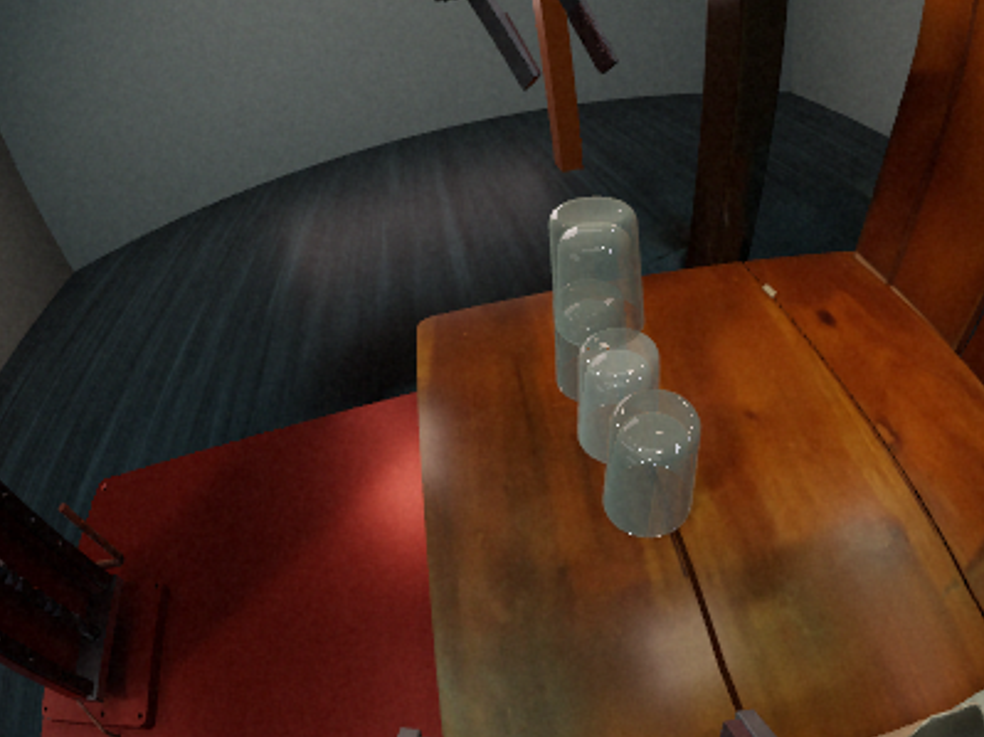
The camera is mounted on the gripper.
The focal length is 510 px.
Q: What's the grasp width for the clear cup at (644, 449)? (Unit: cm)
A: Close to 4 cm.
